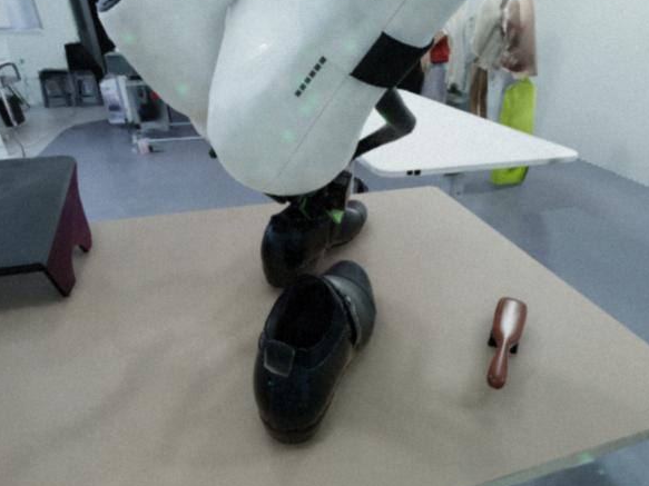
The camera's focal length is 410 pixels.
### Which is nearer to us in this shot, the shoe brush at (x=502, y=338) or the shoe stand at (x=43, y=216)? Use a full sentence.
Of the two, the shoe brush at (x=502, y=338) and the shoe stand at (x=43, y=216), the one nearest the camera is the shoe brush.

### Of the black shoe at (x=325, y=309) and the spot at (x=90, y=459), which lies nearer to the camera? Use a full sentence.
Comparing the black shoe at (x=325, y=309) and the spot at (x=90, y=459), the smaller distance from the camera belongs to the spot at (x=90, y=459).

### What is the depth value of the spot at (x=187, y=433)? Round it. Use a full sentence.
The spot at (x=187, y=433) appears at a camera distance of 37 cm.

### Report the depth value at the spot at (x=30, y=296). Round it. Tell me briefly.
The depth of the spot at (x=30, y=296) is 55 cm.

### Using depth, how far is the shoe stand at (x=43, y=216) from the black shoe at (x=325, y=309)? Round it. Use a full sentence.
The straight-line distance between the shoe stand at (x=43, y=216) and the black shoe at (x=325, y=309) is 41 cm.

